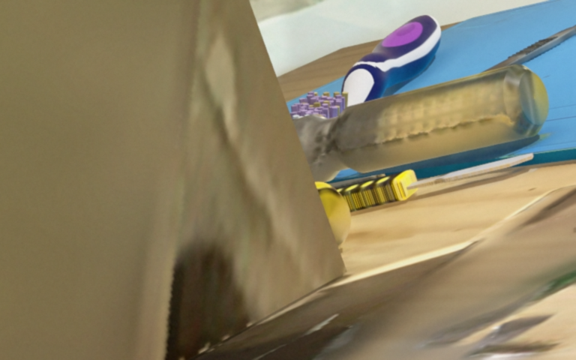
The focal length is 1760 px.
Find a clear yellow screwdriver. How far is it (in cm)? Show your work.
Pixel: (470, 112)
Endpoints: (415, 89), (432, 158)
Size in pixels = √((432 - 415)² + (158 - 89)²) = 71 px
True size ≈ 1.9 cm
Distance from the camera = focal length · true size / size in pixels = 1760 · 1.9 / 71 = 47.1 cm
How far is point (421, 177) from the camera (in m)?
0.475
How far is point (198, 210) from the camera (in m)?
0.376
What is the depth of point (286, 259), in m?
0.389
